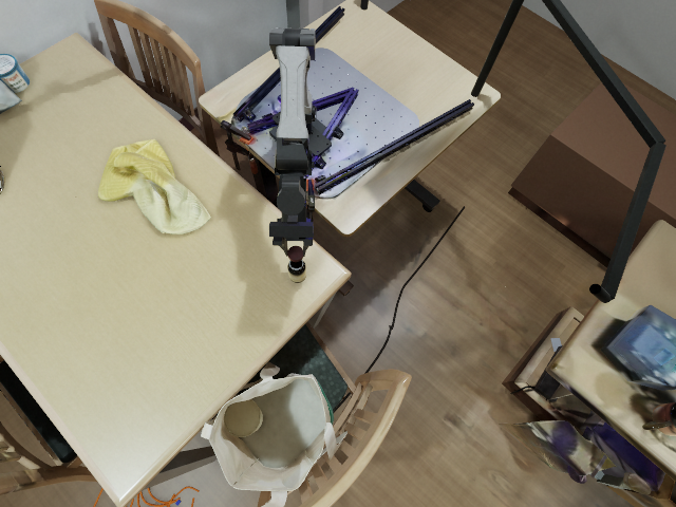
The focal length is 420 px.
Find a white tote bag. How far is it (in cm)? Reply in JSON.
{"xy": [299, 410], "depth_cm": 128.6}
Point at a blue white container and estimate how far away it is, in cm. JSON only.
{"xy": [13, 82], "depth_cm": 130.5}
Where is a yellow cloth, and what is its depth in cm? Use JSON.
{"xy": [128, 176], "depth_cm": 119.1}
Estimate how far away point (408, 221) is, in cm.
208.6
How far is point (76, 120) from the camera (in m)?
1.308
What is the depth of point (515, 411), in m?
1.751
